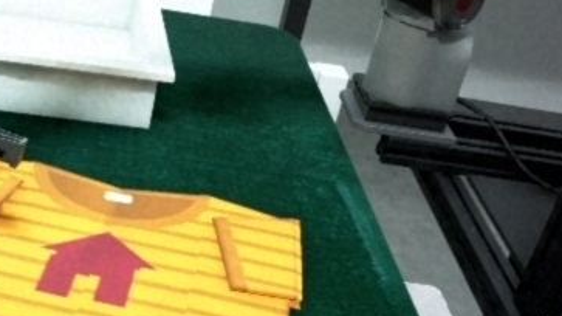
> How far from the camera would you say pixel (x=250, y=262) is (meters)? Reply in plain English.
I'd say 0.790 metres.
> In this picture, how far from the camera is pixel (x=503, y=307) (meters)? Reply in plain English.
The depth is 0.828 metres.
> Can you tell how far pixel (x=389, y=129) is from the camera (meters)? Reply in plain English.
The depth is 1.007 metres.
> How far does the camera sit from pixel (x=547, y=174) (meters)? Reply in plain English.
Approximately 1.057 metres.
> What's the depth to pixel (x=434, y=72) (meters)? Reply in plain English.
0.999 metres or so.
> What's the distance from my viewpoint to pixel (x=141, y=109) (meters)? Reply in plain English.
Estimated at 0.972 metres.
